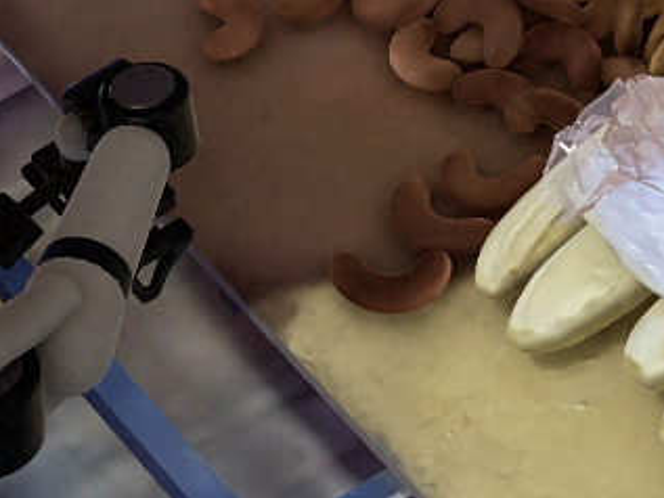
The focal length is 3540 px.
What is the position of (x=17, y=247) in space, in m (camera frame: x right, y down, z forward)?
(-0.228, -0.001, 2.564)

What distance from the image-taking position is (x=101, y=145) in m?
2.418

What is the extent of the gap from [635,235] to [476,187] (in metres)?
0.188

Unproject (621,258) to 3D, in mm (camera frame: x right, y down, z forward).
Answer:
(226, 7, 2764)

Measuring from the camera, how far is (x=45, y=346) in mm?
2282

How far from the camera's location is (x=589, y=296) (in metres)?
2.770

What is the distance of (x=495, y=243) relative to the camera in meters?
2.812

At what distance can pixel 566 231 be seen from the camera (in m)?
2.822

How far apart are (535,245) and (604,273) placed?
0.214 ft

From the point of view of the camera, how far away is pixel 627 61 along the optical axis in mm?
2979

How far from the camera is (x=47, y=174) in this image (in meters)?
2.611

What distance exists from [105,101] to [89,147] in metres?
0.076

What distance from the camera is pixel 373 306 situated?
283.8 centimetres

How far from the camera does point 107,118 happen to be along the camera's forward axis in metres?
2.438

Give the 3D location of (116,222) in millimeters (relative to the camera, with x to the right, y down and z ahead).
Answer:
(-144, -17, 2358)
